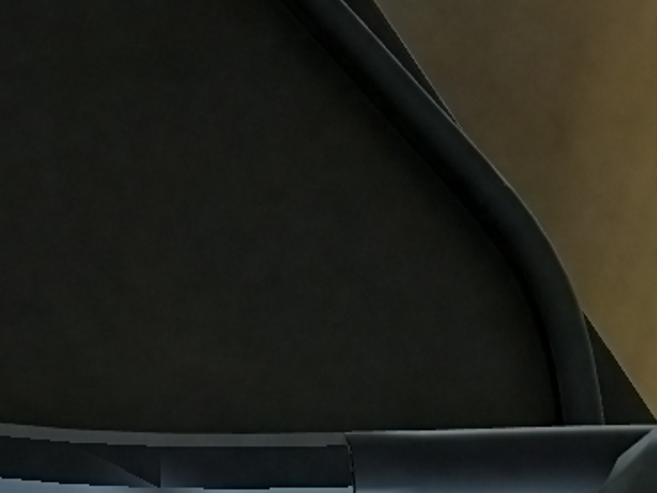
How far from the camera would you say the spot at pixel x=109, y=225 is?
A) 56 cm B) 30 cm C) 16 cm
B)
Which one's nearer, the spot at pixel x=259, y=29 or the spot at pixel x=586, y=393?
A) the spot at pixel x=259, y=29 B) the spot at pixel x=586, y=393
B)
Pick the nearer of the spot at pixel x=613, y=118 and the spot at pixel x=83, y=213.
A) the spot at pixel x=83, y=213 B) the spot at pixel x=613, y=118
A)
What is the Euclidean distance between the spot at pixel x=625, y=479 and the spot at pixel x=418, y=443?
A) 5 cm B) 2 cm C) 3 cm
B)
The spot at pixel x=418, y=443 closer than 50 cm to the lens?
A) Yes B) No
A)
Find the depth of the spot at pixel x=625, y=479.
A) 4 cm B) 14 cm C) 8 cm D) 25 cm
D)
Let me check the distance from the spot at pixel x=109, y=225 to the spot at pixel x=613, y=118.
A) 39 cm B) 12 cm C) 7 cm D) 22 cm
A)
